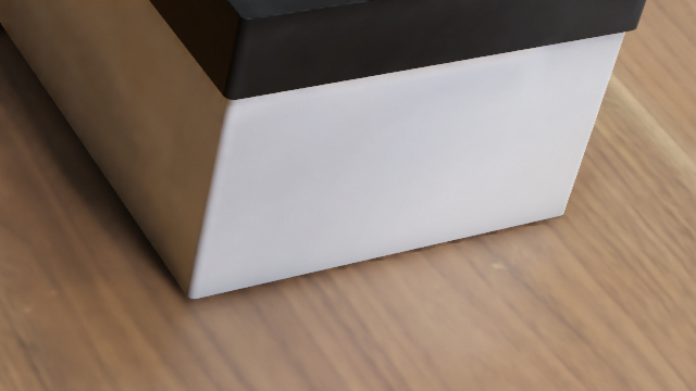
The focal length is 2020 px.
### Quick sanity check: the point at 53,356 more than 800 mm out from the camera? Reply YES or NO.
NO

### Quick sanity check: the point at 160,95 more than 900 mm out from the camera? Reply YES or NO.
NO

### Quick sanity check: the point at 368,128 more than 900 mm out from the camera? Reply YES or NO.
NO

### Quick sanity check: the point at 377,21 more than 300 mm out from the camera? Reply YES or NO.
YES

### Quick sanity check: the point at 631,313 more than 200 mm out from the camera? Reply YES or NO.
YES

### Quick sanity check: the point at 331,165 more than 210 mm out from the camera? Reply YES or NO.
YES

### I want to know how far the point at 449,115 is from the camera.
477 mm

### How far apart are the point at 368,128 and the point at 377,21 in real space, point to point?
33 mm

